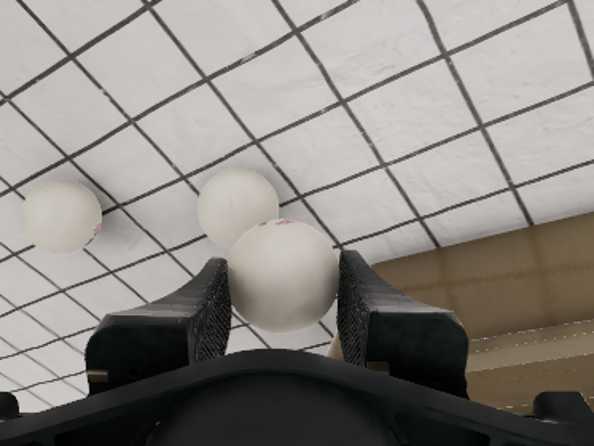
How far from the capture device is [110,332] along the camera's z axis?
0.14 meters

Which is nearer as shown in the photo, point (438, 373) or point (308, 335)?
point (438, 373)

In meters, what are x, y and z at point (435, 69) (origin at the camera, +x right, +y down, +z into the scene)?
(0.057, -0.063, 0.242)

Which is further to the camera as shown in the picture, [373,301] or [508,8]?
[508,8]

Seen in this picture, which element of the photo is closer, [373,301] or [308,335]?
[373,301]

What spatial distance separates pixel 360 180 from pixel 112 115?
12.4 cm

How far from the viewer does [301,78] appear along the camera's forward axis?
25.4 cm

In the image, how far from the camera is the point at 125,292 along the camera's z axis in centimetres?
38.4

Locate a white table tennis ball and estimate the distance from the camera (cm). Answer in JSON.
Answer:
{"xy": [59, 222], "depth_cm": 29.2}

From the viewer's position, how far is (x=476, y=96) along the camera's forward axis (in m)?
0.25

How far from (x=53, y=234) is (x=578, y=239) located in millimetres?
250

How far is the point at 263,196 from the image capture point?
10.77 inches

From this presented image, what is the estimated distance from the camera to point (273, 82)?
257 millimetres

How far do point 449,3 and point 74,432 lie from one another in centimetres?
19.1

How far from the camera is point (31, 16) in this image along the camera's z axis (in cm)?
25.1

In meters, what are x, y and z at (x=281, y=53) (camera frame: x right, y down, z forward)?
(-0.007, -0.071, 0.247)

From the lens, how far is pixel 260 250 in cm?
18.8

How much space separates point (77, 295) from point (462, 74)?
11.22 inches
